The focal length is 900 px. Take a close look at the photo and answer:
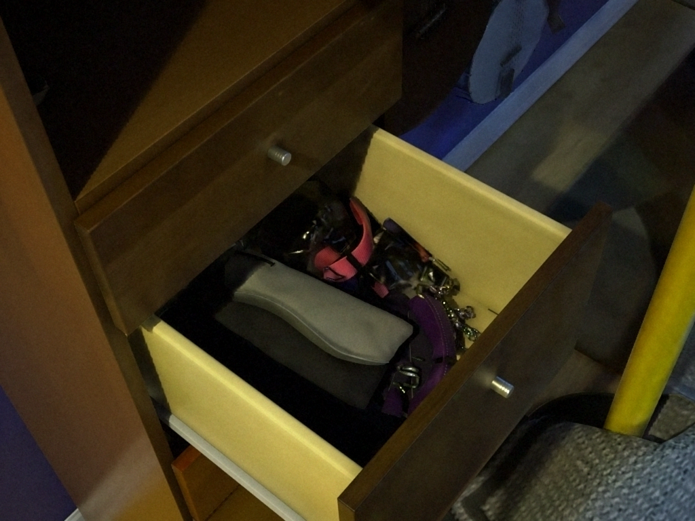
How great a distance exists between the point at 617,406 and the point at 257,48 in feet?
3.12

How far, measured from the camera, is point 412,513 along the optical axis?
0.73m

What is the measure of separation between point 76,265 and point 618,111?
1.88 m

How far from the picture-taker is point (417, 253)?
920mm

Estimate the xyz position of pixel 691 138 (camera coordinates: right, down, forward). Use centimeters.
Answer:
(83.1, -29.4, 217.4)

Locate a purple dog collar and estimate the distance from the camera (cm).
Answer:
(440, 321), 85.2 cm

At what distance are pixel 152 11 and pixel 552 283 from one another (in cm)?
39.2

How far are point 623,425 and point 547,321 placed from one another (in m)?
0.73

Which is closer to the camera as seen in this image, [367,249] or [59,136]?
[59,136]

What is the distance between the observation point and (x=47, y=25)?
2.388 feet

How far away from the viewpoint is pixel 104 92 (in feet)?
2.20

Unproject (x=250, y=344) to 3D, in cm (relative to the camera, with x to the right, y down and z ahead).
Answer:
(-8.9, 7.7, 82.1)

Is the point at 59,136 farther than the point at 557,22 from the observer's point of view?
No

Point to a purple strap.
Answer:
(396,407)

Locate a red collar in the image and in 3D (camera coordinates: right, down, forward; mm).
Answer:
(328, 256), at (-18, -4, 885)

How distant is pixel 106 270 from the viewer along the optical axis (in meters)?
0.64

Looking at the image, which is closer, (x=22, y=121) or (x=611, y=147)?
(x=22, y=121)

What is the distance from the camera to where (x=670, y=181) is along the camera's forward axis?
2.09 meters

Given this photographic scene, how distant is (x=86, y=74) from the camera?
686mm

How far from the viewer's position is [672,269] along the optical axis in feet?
3.73
